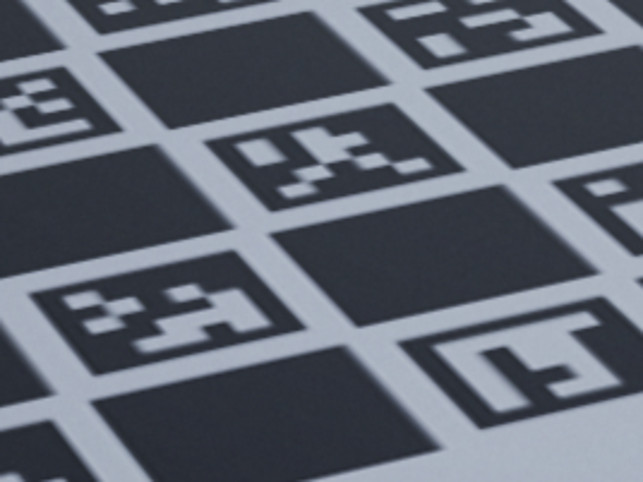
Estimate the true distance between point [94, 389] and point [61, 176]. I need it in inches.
1.5 inches
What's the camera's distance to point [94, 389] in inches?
12.2 inches
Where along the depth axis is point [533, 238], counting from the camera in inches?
12.9 inches
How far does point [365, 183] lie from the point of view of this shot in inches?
13.4 inches
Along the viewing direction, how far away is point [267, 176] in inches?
13.5 inches
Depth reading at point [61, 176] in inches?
13.6 inches
